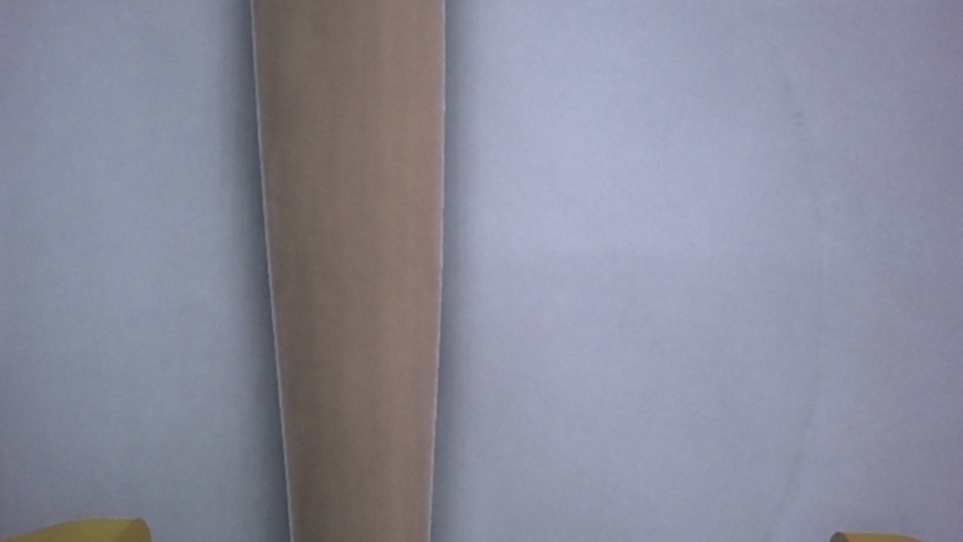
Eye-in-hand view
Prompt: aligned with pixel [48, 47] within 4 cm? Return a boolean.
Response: False

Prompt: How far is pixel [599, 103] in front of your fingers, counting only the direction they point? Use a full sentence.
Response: The along-axis distance from the fingertips to pixel [599, 103] works out to 6.8 cm.

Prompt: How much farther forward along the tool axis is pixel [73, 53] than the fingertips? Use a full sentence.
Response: Ignoring sideways offset, pixel [73, 53] is ahead of the fingertips along the gripper's axis by 7.5 cm.

